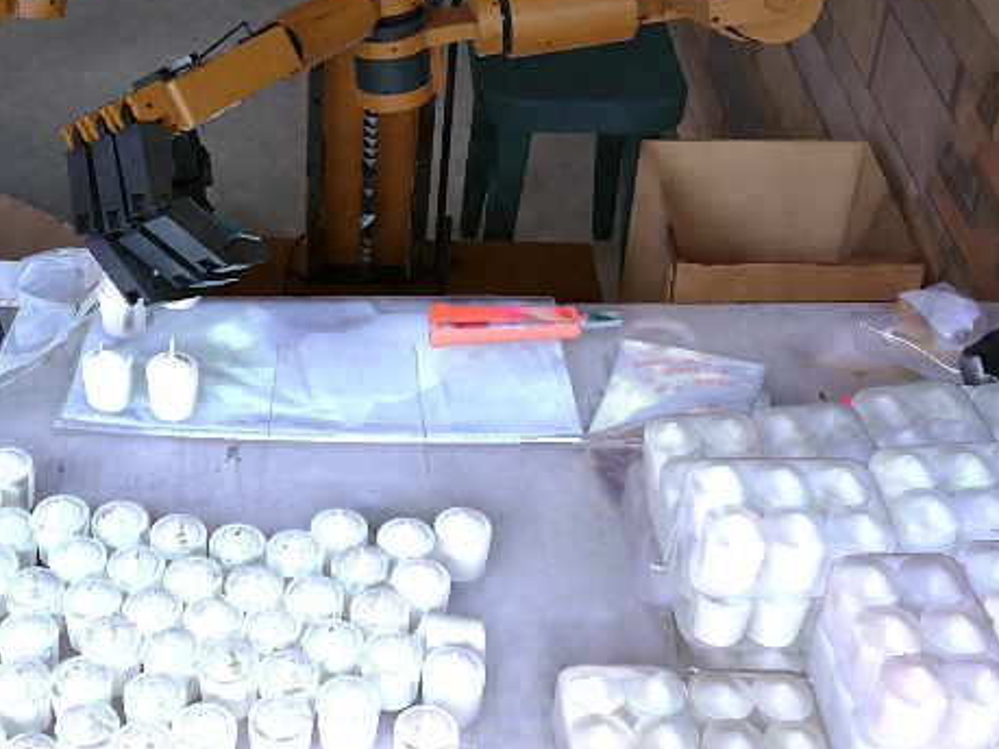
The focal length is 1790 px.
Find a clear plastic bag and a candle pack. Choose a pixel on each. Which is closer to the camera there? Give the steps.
Clear plastic bag: pixel (318, 399), depth ≈ 135.3 cm
Candle pack: pixel (802, 506), depth ≈ 106.7 cm
Depths: 106.7 < 135.3
Closer to the camera: candle pack
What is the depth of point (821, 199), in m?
2.028
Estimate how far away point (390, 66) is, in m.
1.507
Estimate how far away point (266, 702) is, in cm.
108.4
